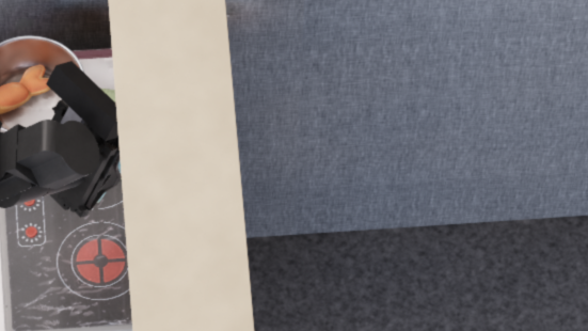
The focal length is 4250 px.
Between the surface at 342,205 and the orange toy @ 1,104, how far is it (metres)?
0.73
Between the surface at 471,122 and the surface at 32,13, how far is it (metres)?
0.60
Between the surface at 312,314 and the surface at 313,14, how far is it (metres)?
0.57
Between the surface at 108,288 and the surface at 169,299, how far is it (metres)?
0.48
